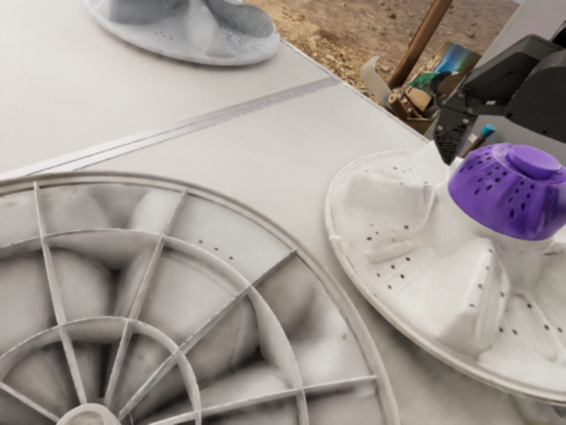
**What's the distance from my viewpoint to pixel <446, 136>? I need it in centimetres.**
Pixel <446, 136> sits about 26.5 cm away.

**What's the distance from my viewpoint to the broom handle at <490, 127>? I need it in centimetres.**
The broom handle at <490, 127> sits about 81.7 cm away.

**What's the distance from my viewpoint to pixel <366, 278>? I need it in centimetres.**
Pixel <366, 278> sits about 26.5 cm away.

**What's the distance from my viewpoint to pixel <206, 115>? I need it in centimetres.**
Pixel <206, 115> sits about 38.0 cm away.

